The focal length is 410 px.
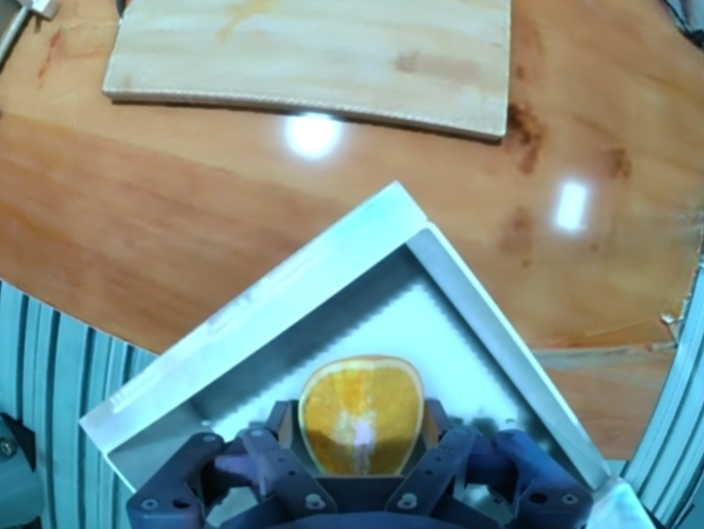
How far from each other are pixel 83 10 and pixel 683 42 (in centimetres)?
61.5

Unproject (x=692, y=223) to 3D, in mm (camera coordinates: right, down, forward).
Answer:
(329, -33, 304)

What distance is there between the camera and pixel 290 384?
21.3cm

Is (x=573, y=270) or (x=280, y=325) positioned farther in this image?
(x=573, y=270)

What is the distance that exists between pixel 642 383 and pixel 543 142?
24.7 cm

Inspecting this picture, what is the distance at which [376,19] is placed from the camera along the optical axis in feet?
0.908

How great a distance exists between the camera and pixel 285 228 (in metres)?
0.306

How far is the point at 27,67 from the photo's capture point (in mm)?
294

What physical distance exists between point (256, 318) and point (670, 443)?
461 millimetres

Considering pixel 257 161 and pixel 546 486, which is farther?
pixel 257 161

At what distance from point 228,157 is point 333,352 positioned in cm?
17.8

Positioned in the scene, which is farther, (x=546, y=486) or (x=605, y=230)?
(x=605, y=230)

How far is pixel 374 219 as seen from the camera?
124 millimetres

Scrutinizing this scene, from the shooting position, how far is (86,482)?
33.3cm

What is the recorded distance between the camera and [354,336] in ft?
0.692

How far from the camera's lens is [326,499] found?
0.345 feet

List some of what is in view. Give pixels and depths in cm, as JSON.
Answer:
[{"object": "cut orange", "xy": [363, 427], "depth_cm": 17.5}, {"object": "wooden cutting board", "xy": [265, 31], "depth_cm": 27.8}]

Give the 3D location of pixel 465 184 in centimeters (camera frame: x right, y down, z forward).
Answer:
(8.7, -6.0, 30.3)
